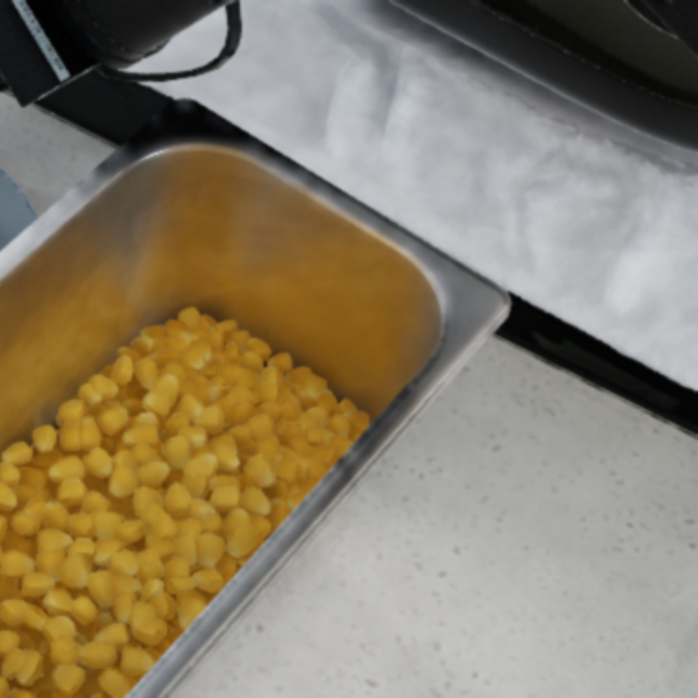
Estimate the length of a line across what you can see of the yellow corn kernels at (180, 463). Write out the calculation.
Actual size ≈ 4.2 cm
Edge pixels: (138, 482), (233, 440)
Apparent size = sqrt((233 - 138)^2 + (482 - 440)^2) = 104 px
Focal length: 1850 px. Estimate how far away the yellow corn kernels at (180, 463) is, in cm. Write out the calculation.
Distance from the camera = focal length * actual size / apparent size = 1850 * 4.2 / 104 = 74.7 cm
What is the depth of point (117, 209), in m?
0.707
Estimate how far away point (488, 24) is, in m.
0.825
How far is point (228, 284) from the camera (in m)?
0.756
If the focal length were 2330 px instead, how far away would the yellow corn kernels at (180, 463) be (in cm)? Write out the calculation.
Distance from the camera = focal length * actual size / apparent size = 2330 * 4.2 / 104 = 94.1 cm
